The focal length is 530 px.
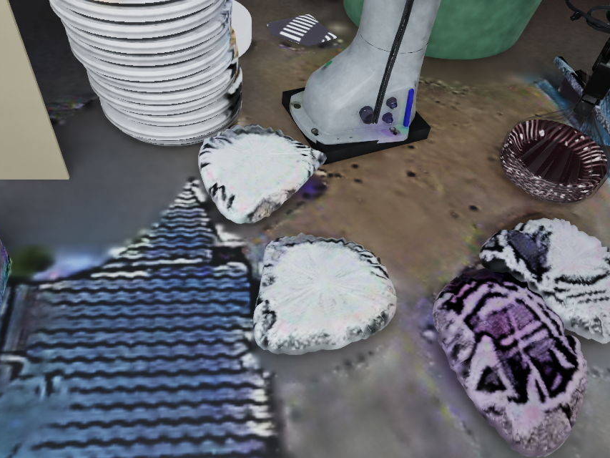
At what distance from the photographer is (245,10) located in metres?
1.065

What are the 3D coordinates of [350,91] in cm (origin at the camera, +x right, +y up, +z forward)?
(7.0, 21.4, 81.7)

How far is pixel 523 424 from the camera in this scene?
0.551m

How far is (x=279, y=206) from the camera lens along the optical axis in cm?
75.0

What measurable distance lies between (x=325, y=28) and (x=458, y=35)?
0.890 ft

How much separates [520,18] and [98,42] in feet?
2.716

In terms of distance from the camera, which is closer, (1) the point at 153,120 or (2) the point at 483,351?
(2) the point at 483,351

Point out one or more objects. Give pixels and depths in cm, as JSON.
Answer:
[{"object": "striped flat sheet", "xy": [309, 26], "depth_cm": 109.6}]

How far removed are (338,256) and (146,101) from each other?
0.344 metres

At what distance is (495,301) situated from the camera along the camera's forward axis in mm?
646

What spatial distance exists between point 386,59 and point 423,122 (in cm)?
15.5

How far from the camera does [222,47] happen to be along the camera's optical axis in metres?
0.734

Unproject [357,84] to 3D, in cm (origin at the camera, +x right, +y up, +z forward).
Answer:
(8.2, 22.3, 81.5)

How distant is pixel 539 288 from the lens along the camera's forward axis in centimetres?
66.5

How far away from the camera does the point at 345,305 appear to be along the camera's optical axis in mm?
631

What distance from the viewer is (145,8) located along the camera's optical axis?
1.946ft

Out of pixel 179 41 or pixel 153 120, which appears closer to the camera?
pixel 179 41

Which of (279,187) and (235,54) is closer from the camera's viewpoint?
(279,187)
